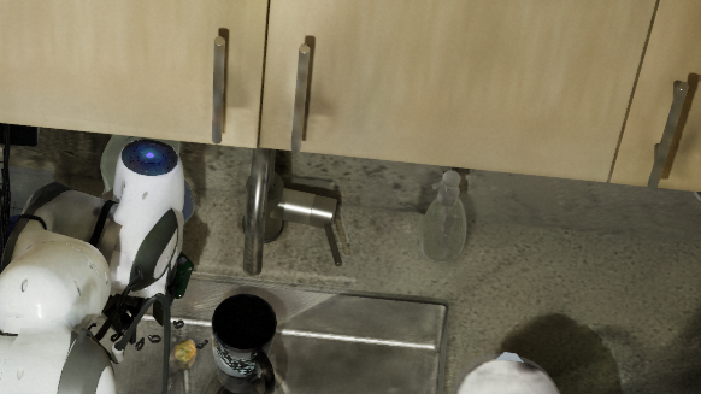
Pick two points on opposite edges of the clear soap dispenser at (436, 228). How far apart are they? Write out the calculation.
True size ≈ 5.9 cm
Edges: (421, 227), (465, 231)
Apparent size = √((465 − 421)² + (231 − 227)²) = 44 px
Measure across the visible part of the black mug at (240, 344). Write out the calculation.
True size ≈ 8.1 cm
Edges: (212, 344), (272, 346)
Apparent size = √((272 − 212)² + (346 − 344)²) = 60 px
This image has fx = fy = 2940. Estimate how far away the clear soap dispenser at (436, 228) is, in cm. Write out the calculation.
Depth = focal length × true size ÷ apparent size = 2940 × 5.9 ÷ 44 = 394.2 cm
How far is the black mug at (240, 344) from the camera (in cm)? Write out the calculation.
Depth = focal length × true size ÷ apparent size = 2940 × 8.1 ÷ 60 = 396.9 cm
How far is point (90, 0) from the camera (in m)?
3.148
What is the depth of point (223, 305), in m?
3.930
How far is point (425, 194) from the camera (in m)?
3.974
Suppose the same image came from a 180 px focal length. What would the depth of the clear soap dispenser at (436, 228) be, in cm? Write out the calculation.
Depth = focal length × true size ÷ apparent size = 180 × 5.9 ÷ 44 = 24.1 cm
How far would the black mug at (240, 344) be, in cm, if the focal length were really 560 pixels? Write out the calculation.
Depth = focal length × true size ÷ apparent size = 560 × 8.1 ÷ 60 = 75.6 cm
